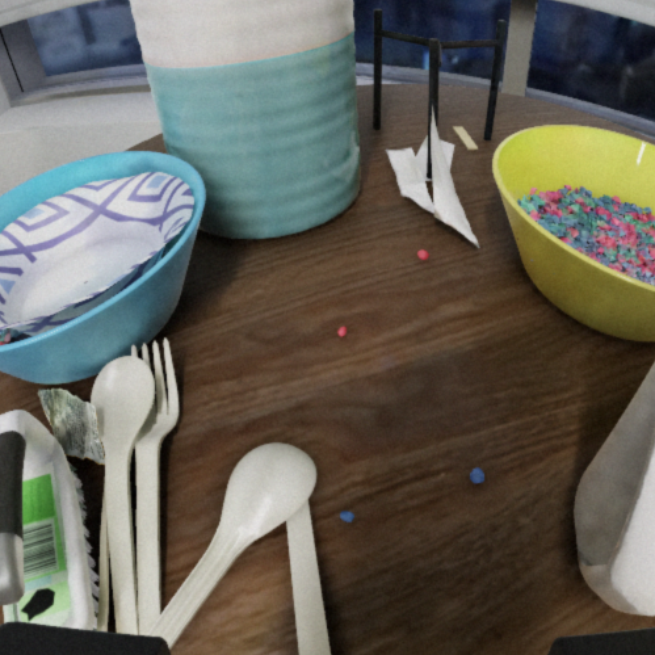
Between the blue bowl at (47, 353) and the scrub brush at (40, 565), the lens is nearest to the scrub brush.
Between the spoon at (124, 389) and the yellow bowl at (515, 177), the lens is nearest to the spoon.
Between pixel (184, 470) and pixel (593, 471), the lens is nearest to pixel (593, 471).
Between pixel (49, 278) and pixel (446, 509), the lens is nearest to pixel (446, 509).
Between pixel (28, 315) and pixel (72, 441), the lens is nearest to pixel (72, 441).
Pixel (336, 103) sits 12.6 inches from the camera.
